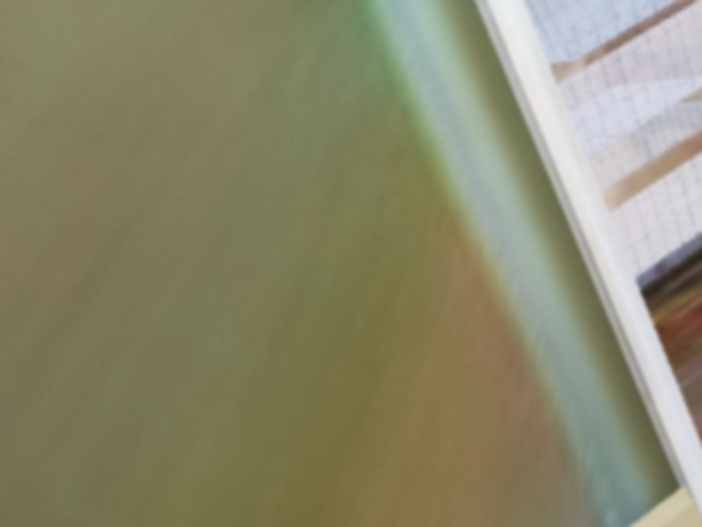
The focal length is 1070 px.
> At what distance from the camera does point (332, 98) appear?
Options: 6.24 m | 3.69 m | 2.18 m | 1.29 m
1.29 m
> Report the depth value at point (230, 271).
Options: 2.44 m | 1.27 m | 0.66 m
1.27 m
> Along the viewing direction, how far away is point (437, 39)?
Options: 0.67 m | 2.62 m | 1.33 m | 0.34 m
1.33 m
